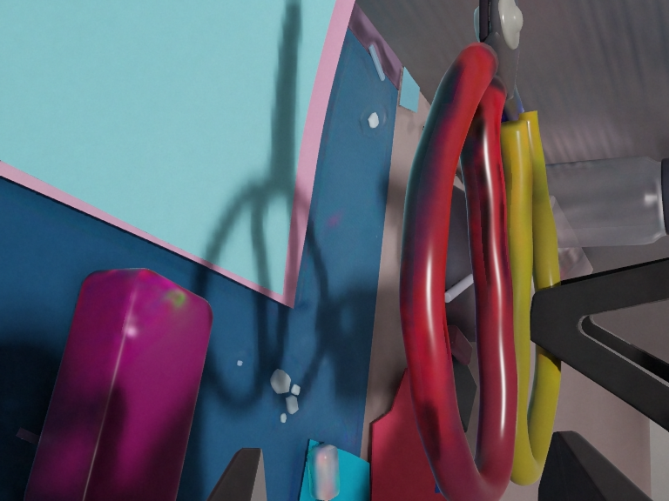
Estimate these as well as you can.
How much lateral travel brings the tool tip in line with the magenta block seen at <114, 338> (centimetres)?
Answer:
8.3 centimetres to the left
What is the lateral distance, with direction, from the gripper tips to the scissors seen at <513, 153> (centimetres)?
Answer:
3.8 centimetres to the right
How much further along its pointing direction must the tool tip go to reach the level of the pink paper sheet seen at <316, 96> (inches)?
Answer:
approximately 12.3 inches
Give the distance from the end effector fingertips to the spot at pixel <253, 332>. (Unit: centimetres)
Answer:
approximately 24.8 centimetres
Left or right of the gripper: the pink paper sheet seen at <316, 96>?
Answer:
left
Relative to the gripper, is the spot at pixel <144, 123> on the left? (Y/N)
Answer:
Y
